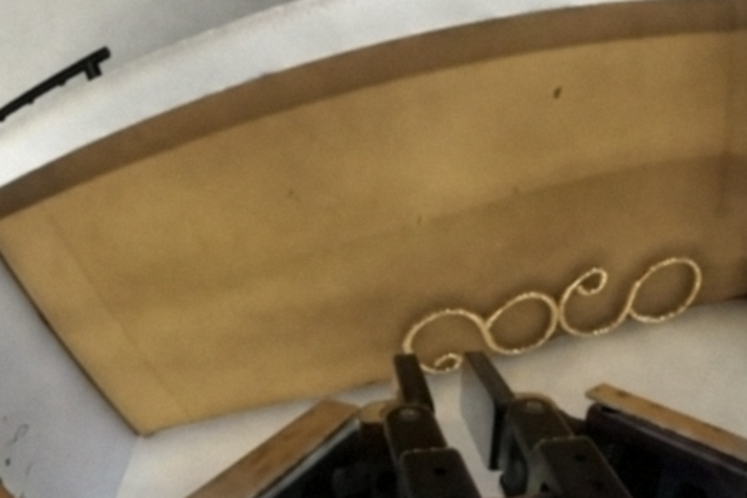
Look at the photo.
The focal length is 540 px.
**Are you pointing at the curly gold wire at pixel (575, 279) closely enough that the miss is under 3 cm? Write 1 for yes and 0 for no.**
0

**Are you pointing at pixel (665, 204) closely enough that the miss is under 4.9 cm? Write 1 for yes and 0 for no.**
0

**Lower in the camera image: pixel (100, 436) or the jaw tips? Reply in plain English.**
In the camera image, pixel (100, 436) appears lower than the jaw tips.

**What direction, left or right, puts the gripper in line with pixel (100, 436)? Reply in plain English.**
With respect to the fingers, pixel (100, 436) is located on the left.

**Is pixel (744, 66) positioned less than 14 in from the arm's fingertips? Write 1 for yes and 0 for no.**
1

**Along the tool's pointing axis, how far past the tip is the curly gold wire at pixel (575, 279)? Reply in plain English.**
Along where the gripper points, the separation between its tips and the curly gold wire at pixel (575, 279) is 4.8 cm.

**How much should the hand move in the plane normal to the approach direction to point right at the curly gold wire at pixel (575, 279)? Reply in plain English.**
To center the curly gold wire at pixel (575, 279) on the tool axis, the gripper moves 6.7 cm to the right and 2.0 cm up.

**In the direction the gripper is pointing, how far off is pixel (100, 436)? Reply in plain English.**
Ignoring sideways offset, pixel (100, 436) is ahead of the fingertips along the tool axis by 5.4 cm.

